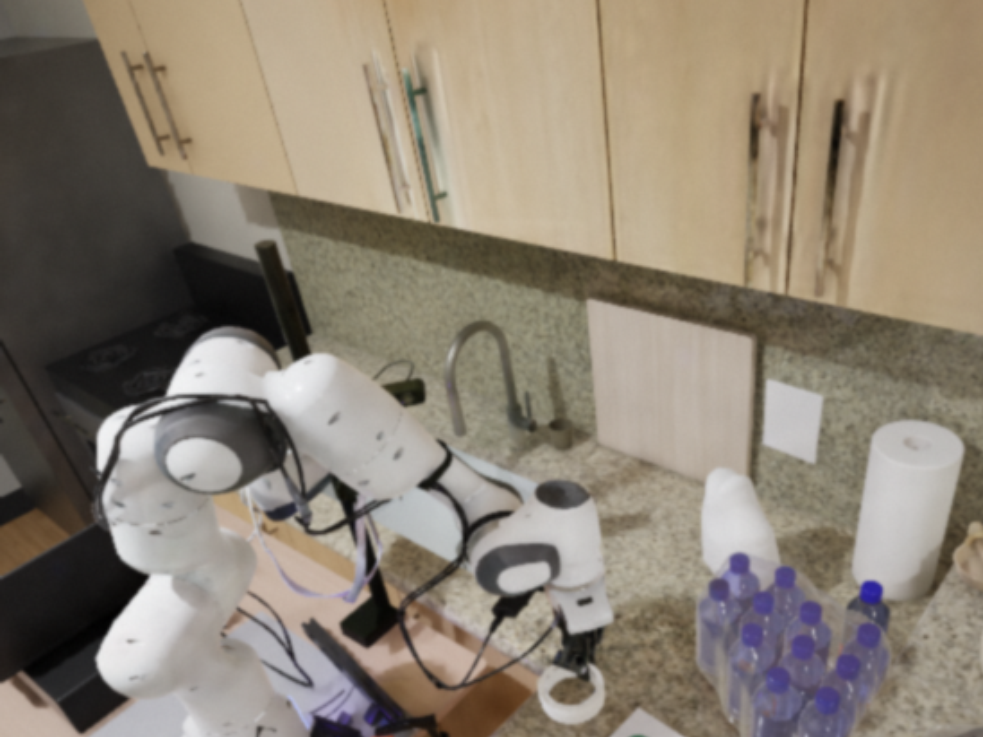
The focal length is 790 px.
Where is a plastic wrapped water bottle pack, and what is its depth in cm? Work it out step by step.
Pixel: (795, 653)
Edge pixels: (696, 618), (858, 719)
Apparent size = sqrt((858 - 696)**2 + (719 - 618)**2) = 191 px
Actual size ~ 27.7 cm
Depth = focal length * actual size / apparent size = 790 * 27.7 / 191 = 114.6 cm
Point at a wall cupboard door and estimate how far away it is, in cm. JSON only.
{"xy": [926, 158], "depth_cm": 83.2}
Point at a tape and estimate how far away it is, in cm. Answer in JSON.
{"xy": [551, 705], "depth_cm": 116.0}
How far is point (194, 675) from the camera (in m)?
0.974
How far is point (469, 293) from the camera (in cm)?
189.4
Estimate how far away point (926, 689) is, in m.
1.071
